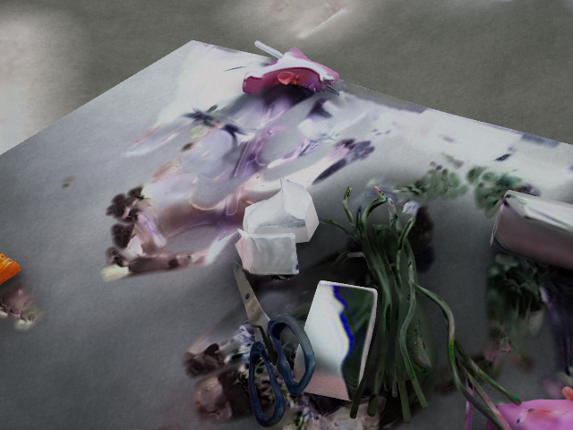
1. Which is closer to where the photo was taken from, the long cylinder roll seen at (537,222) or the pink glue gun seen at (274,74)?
The long cylinder roll
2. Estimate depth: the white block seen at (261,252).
About 52 centimetres
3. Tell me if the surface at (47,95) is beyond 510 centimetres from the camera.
No
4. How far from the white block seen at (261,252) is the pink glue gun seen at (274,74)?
About 34 centimetres
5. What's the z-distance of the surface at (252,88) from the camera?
About 77 centimetres
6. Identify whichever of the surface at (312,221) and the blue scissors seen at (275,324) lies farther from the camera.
The surface at (312,221)
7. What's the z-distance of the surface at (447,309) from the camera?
About 48 centimetres
